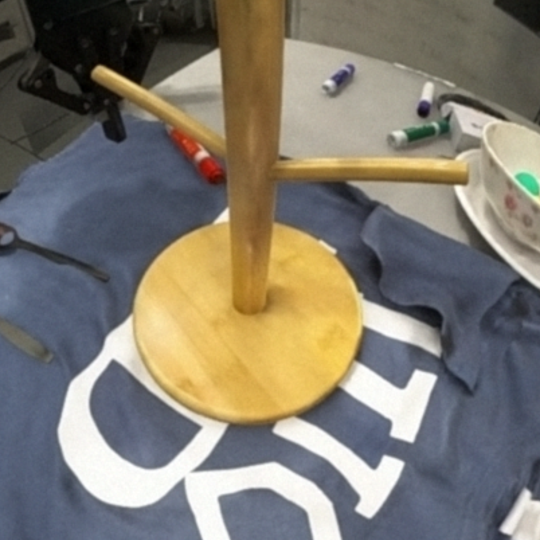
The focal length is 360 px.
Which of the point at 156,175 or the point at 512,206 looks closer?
the point at 512,206

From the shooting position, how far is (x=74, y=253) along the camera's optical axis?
0.278 m

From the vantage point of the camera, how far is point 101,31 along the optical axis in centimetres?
20.1

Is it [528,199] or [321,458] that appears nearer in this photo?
[321,458]

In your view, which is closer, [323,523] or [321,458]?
[323,523]

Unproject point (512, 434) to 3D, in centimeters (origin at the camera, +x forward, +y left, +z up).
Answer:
(20.8, -18.8, -11.7)

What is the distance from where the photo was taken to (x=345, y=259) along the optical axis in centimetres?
28.5

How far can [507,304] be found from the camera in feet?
0.885

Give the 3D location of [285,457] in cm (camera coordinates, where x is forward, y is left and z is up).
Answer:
(19.6, -1.3, -11.2)

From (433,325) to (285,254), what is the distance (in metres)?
0.129

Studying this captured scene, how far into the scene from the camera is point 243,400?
204mm

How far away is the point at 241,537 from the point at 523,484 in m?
0.204

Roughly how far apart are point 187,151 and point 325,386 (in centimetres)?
26.6

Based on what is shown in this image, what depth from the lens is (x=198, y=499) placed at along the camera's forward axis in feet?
0.564

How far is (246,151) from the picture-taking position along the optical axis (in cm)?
13.6

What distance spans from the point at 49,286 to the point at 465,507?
1.166 feet

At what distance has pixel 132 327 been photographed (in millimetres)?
236
